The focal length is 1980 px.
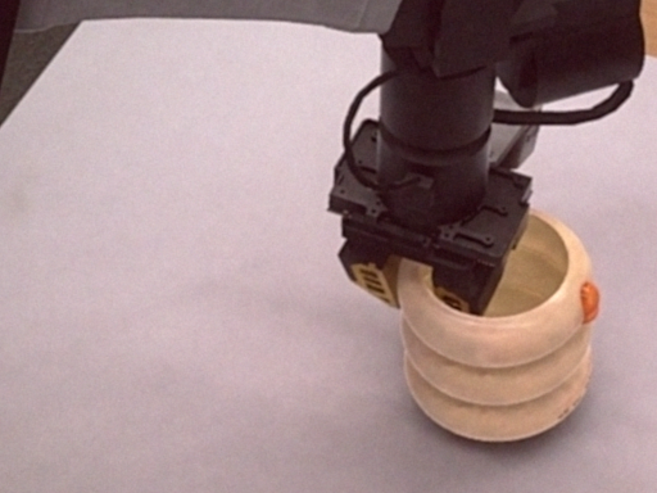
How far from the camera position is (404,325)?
1072 millimetres

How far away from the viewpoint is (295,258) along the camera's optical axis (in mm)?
1201

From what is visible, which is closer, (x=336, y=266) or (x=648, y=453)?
(x=648, y=453)

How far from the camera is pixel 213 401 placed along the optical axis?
1.132m

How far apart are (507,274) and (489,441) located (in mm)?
95

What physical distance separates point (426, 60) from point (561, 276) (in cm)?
21.9

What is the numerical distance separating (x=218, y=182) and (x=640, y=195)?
0.865ft

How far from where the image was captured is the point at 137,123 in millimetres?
1289

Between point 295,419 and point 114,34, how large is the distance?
35.7 centimetres

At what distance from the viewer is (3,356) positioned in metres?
1.164

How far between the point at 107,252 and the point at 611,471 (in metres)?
0.341

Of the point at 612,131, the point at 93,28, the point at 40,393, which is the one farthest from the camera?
the point at 93,28

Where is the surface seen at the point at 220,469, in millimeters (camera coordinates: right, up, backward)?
(-60, -124, -1100)

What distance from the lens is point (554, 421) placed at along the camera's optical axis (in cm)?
107.4

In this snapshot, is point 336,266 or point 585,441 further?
point 336,266

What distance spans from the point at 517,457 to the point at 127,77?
1.314ft

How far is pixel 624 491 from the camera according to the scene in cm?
107.4

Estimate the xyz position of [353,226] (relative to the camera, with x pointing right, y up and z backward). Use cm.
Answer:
(1.3, 1.0, -101.8)

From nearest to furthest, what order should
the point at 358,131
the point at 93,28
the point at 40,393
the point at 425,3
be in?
the point at 425,3, the point at 358,131, the point at 40,393, the point at 93,28

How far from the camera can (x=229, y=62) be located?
132.3cm

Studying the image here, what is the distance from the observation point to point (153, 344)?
1.163 metres

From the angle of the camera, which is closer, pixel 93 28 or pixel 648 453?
pixel 648 453

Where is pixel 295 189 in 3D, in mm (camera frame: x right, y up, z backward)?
(-21, 36, -1240)
